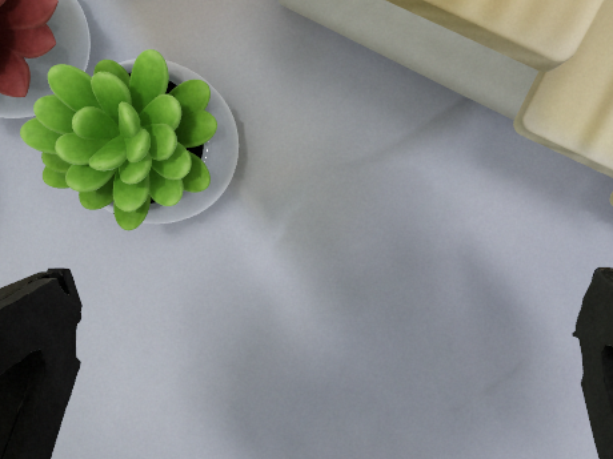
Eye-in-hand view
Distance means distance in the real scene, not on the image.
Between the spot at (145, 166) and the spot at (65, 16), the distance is three inches.
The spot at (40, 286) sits four inches from the camera.
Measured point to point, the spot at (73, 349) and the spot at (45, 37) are six inches apart.
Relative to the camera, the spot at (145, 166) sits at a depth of seven inches.
